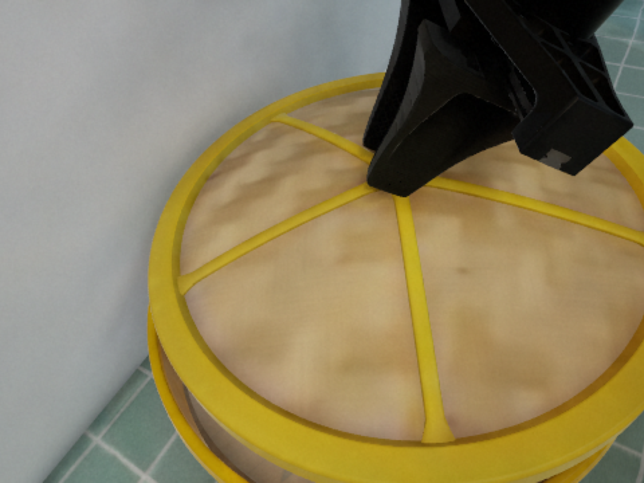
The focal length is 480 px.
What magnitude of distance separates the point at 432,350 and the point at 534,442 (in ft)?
0.15

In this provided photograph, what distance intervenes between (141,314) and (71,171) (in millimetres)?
110

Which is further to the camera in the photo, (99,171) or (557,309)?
(99,171)

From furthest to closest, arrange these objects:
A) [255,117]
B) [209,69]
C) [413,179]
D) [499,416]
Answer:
[255,117]
[209,69]
[413,179]
[499,416]

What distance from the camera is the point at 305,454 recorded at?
171 millimetres

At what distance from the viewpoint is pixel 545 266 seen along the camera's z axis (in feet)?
0.65

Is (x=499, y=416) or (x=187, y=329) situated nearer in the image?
(x=499, y=416)

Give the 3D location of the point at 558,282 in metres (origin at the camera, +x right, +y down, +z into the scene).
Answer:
(0.096, 0.017, 0.194)

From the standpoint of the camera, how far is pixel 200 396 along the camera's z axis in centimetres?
19.1

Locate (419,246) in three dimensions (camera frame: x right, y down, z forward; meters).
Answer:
(0.041, 0.002, 0.203)

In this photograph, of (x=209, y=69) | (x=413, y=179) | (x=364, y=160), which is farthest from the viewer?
(x=209, y=69)

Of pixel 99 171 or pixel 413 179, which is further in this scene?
pixel 99 171

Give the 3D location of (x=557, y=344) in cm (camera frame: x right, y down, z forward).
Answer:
(9.0, 3.9, 18.2)

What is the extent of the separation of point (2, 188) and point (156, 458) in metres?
0.17

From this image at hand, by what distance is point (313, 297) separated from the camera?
201 millimetres

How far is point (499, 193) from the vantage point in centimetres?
21.5

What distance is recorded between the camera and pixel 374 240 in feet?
0.68

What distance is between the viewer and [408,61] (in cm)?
19.0

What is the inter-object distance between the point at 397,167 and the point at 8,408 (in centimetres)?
22.3

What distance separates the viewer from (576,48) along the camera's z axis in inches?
5.82

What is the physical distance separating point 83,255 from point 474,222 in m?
0.19

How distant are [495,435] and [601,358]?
5.2 cm

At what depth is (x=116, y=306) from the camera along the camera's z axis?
280 millimetres
